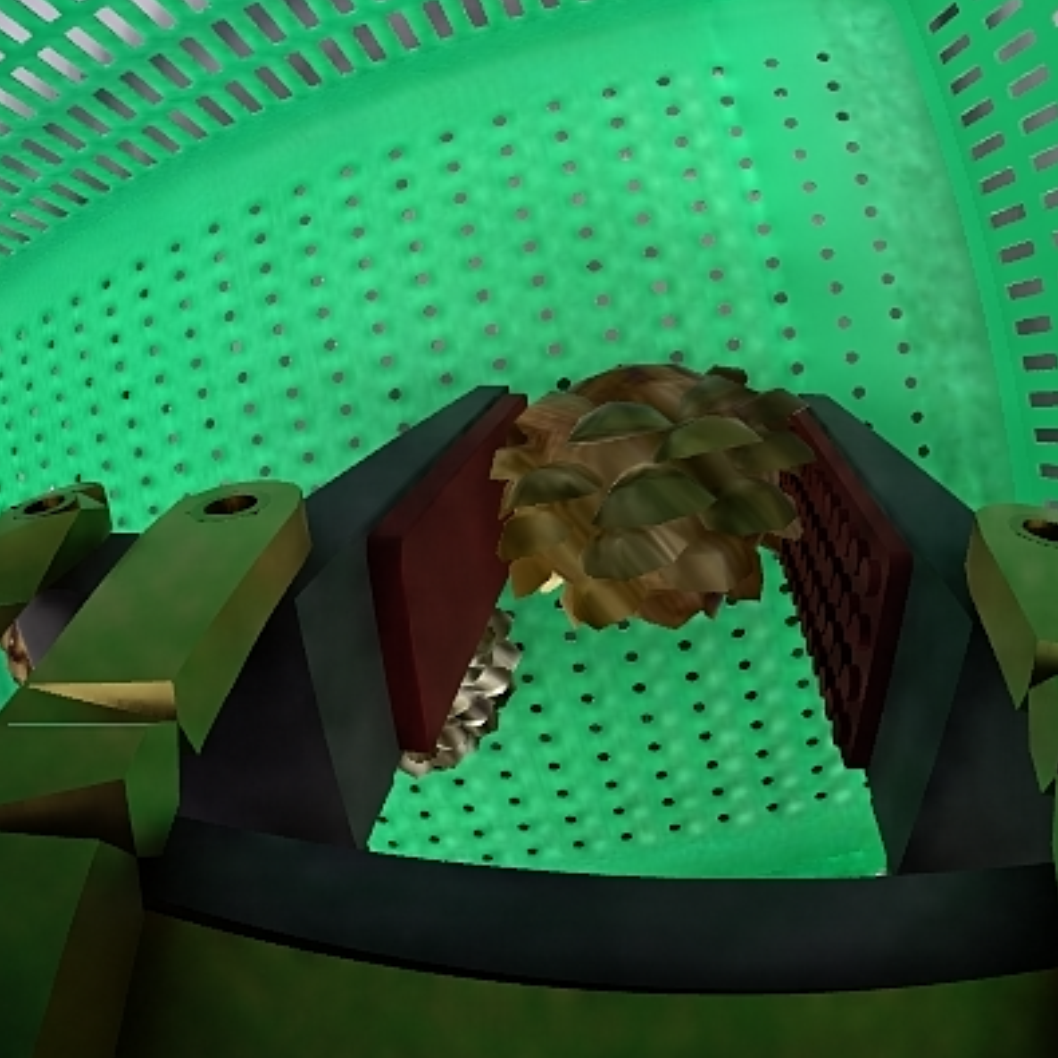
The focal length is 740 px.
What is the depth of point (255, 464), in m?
0.151
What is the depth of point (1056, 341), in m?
0.119
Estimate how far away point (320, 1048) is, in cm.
1.8
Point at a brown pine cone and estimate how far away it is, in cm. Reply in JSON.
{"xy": [633, 515], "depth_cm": 7.4}
